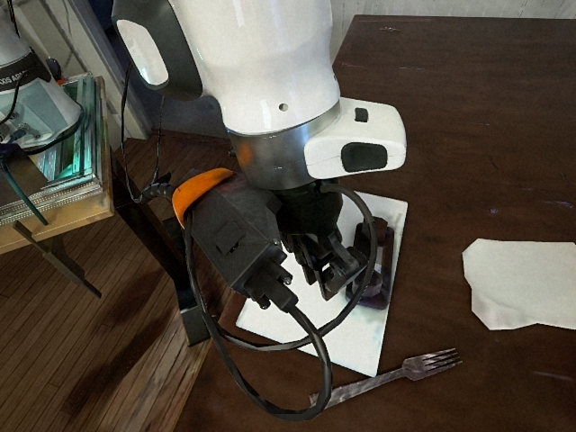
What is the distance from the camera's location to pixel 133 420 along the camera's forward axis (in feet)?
3.402

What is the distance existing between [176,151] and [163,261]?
1011 millimetres

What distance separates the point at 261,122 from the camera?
18.9 cm

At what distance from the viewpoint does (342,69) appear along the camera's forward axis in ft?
2.818

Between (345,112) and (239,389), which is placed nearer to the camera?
(345,112)

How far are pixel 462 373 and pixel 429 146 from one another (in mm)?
436

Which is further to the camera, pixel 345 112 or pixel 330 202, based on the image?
pixel 330 202

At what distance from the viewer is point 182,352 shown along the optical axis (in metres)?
1.161

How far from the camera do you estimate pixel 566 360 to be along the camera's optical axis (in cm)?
37.6

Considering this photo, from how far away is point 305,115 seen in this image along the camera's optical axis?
7.43 inches

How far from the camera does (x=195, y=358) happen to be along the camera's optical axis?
114.2 centimetres

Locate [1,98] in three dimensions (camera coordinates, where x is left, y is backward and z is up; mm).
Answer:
(554, -583, 227)

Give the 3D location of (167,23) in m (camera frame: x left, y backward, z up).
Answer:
(0.072, -0.181, 0.115)

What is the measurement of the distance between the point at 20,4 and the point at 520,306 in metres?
2.072

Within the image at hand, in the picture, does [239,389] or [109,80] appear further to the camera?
[109,80]

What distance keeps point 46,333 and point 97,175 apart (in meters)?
1.055

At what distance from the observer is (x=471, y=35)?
0.913 m
